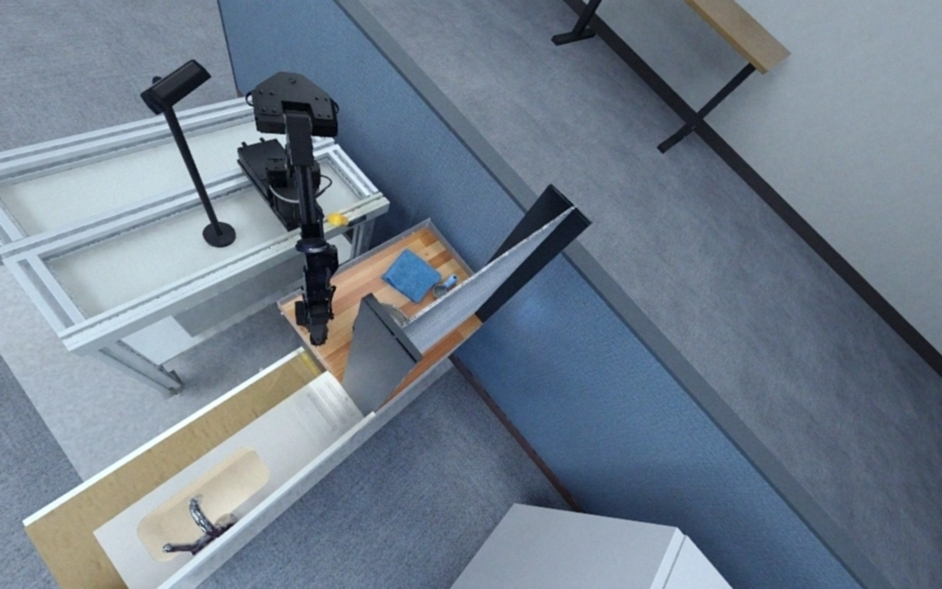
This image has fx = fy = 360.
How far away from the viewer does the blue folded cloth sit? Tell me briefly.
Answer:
Maybe 86.6 cm.
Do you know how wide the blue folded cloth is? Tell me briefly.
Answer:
Close to 10.5 cm.
